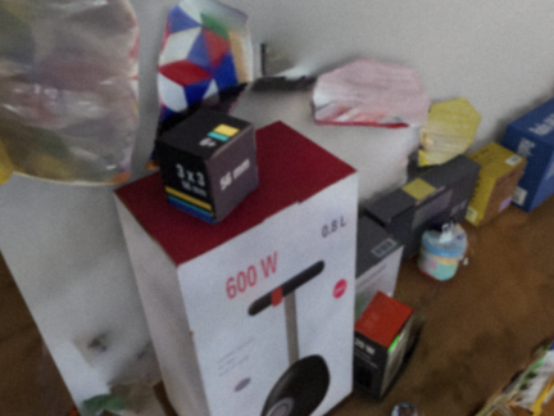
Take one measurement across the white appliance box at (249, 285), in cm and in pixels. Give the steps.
Physical size ≈ 22.2 cm
Edge pixels: (144, 313), (355, 257)
Size in pixels = √((355 − 144)² + (313 − 257)²) = 218 px
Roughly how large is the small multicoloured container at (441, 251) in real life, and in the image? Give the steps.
Physical size ≈ 8.2 cm
Edge pixels: (427, 227), (456, 270)
Size in pixels = √((456 − 427)² + (270 − 227)²) = 52 px
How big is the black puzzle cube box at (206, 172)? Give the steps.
Physical size ≈ 9.8 cm
Edge pixels: (202, 108), (210, 223)
Size in pixels = √((210 − 202)² + (223 − 108)²) = 115 px
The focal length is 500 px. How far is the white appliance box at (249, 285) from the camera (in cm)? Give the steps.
Depth = focal length × physical size ÷ size in pixels = 500 × 22.2 ÷ 218 = 50.9 cm
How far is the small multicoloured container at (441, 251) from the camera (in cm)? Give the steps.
Depth = focal length × physical size ÷ size in pixels = 500 × 8.2 ÷ 52 = 78.8 cm
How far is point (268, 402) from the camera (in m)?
0.53
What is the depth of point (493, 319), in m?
0.73
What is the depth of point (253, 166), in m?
0.43
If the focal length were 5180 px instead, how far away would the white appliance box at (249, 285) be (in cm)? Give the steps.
Depth = focal length × physical size ÷ size in pixels = 5180 × 22.2 ÷ 218 = 527.5 cm
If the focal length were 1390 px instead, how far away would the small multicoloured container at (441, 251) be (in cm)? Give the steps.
Depth = focal length × physical size ÷ size in pixels = 1390 × 8.2 ÷ 52 = 219.2 cm
